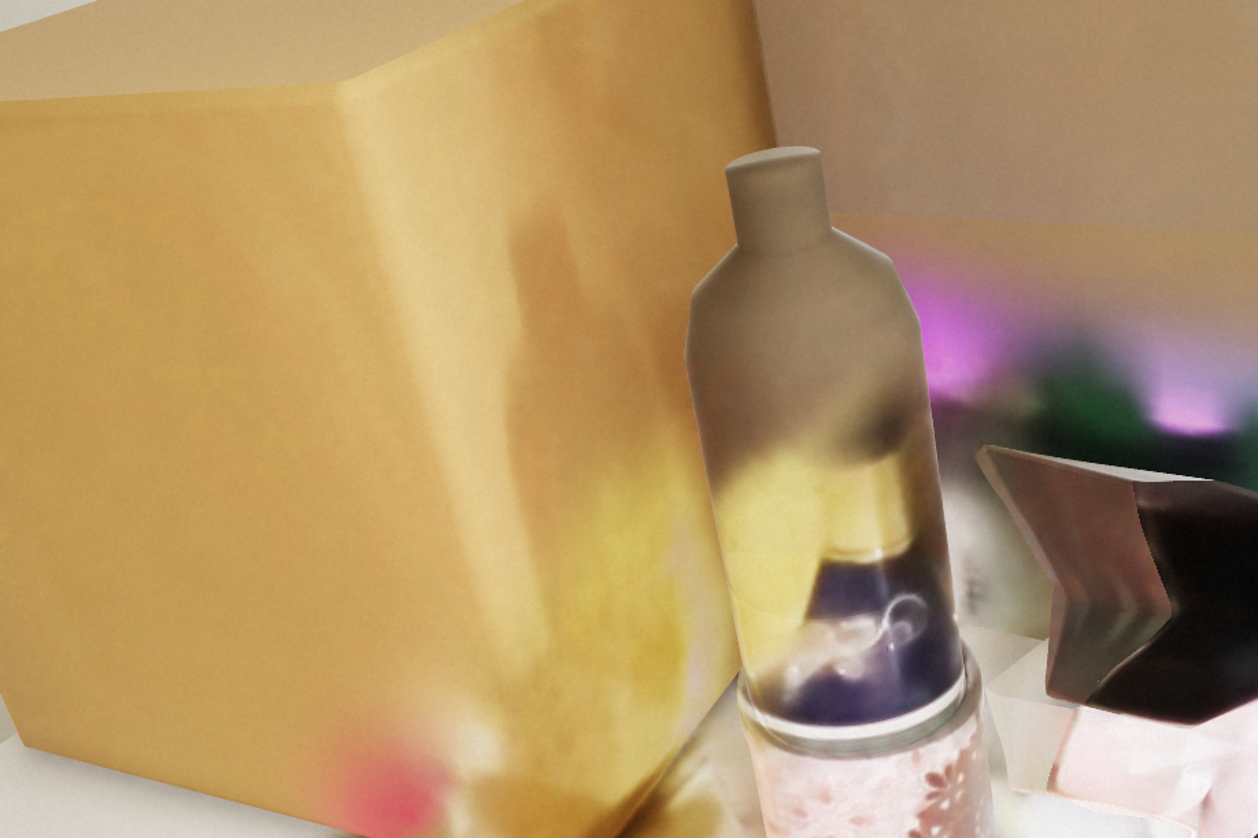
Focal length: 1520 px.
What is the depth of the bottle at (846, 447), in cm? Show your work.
Real span ≈ 7.5 cm
Endpoints: (704, 466), (934, 436)
Apparent span = √((934 - 704)² + (466 - 436)²) = 232 px
Depth = focal length · real span / apparent span = 1520 · 7.5 / 232 = 49.1 cm
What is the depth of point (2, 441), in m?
0.63
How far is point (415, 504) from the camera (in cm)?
52.4
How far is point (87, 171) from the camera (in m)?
0.53
